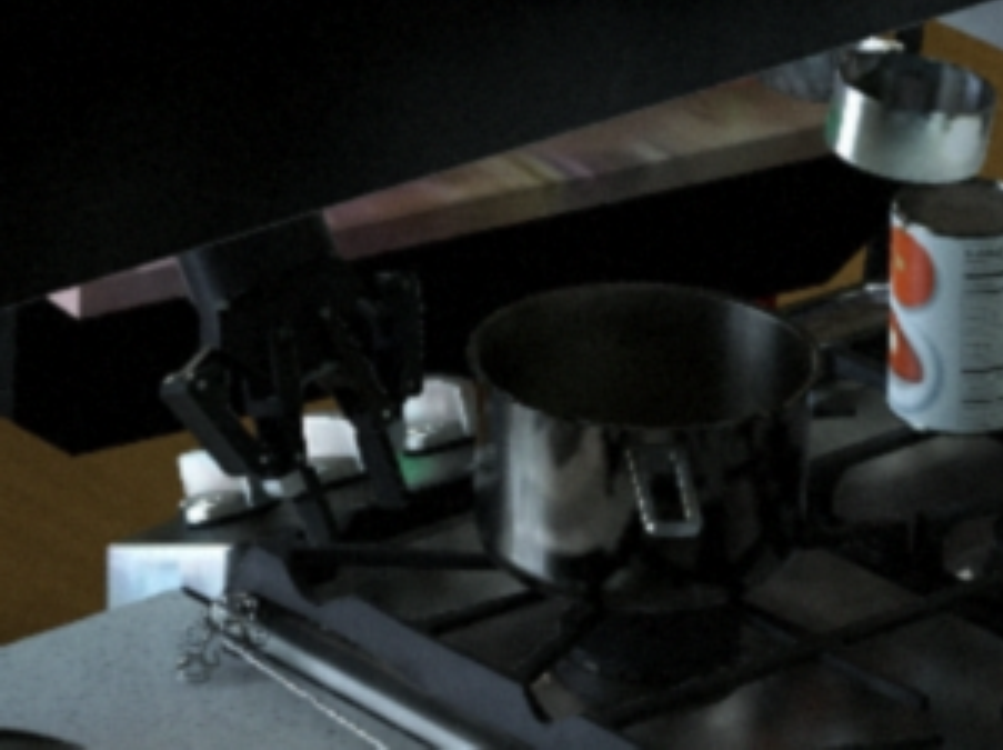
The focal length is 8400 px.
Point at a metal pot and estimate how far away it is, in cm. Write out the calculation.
Position in the image: (654, 458)
Opposite edges: (477, 446), (809, 446)
Span in the image = 809 - 477 = 332 px
Physical span ≈ 15.9 cm
Distance from the camera = focal length × physical span / span in the image = 8400 × 15.9 / 332 = 402.3 cm
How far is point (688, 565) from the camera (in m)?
3.988
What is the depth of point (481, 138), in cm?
324.2
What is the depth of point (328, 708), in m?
3.975
